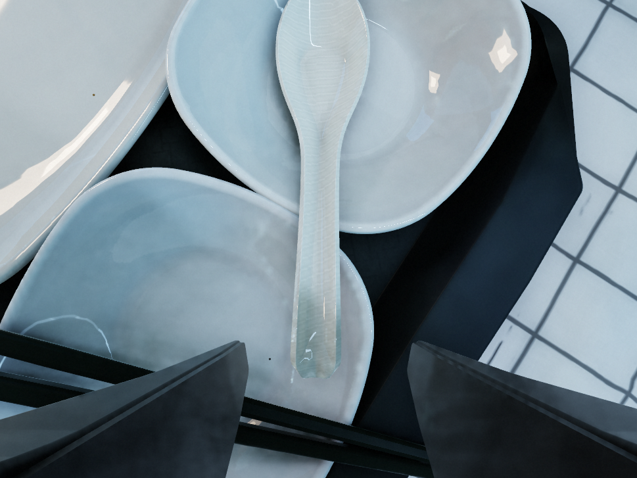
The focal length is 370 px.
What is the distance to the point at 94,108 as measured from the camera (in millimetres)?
157

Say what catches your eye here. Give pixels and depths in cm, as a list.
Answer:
- black chopstick (53, 355): 12.7 cm
- white spoon (317, 105): 15.8 cm

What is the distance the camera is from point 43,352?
4.99 inches

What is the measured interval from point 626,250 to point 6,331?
254 mm

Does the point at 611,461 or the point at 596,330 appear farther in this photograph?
the point at 596,330

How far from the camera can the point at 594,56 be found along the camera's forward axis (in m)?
0.174

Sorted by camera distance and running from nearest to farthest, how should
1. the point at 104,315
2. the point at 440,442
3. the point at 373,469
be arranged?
1. the point at 440,442
2. the point at 373,469
3. the point at 104,315

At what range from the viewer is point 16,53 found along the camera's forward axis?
0.517ft

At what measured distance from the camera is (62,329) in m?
0.146

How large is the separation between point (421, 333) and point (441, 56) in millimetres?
118

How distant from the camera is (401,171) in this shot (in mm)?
152

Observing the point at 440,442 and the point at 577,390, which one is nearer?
the point at 440,442

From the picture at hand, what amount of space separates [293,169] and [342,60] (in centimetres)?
5.6

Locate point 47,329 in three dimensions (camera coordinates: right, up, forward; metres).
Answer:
(-0.101, -0.033, 0.142)

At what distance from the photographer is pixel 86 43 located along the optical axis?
6.23 inches

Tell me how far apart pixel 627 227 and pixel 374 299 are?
12.4 cm

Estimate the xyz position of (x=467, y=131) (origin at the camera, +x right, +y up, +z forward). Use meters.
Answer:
(0.059, 0.043, 0.145)

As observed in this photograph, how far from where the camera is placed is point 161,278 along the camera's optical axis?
16.1cm
